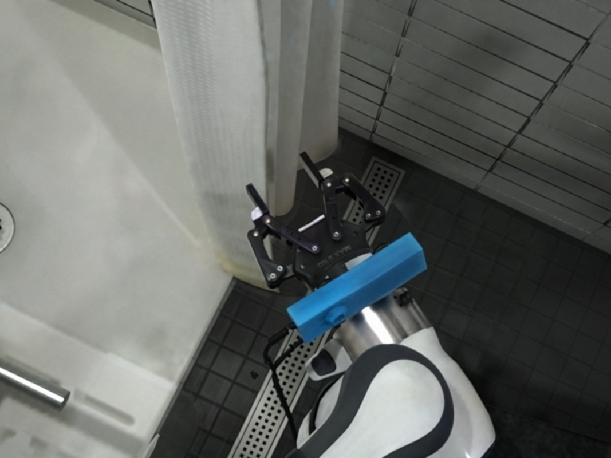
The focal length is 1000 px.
The distance from the camera to the spot at <532, 75> is 1.4 metres.
The camera's distance to the spot at <307, 103> comes out to 1.5 metres.
The spot at <386, 30> appears at a camera distance of 1.5 metres.
The spot at <170, 113> lies at roughly 2.0 metres from the camera.
